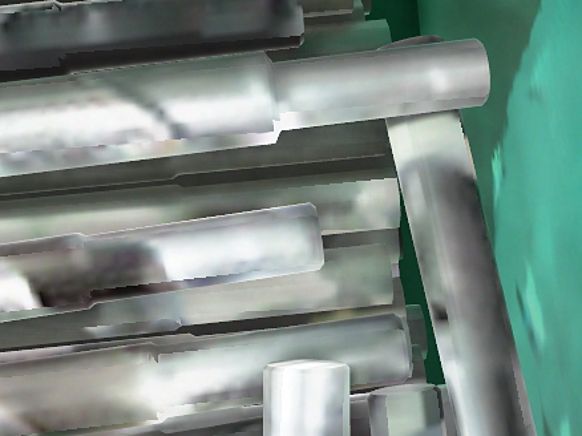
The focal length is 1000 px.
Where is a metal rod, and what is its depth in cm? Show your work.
Location: (456, 214)
Edge pixels: (433, 328), (507, 311)
Size in the image = √((507 − 433)² + (328 − 311)²) = 76 px
True size ≈ 1.1 cm
Distance from the camera = focal length × true size ÷ size in the image = 1000 × 1.1 ÷ 76 = 14.5 cm
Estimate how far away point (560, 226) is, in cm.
14.1
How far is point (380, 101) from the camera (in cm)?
13.1
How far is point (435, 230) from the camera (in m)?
0.14
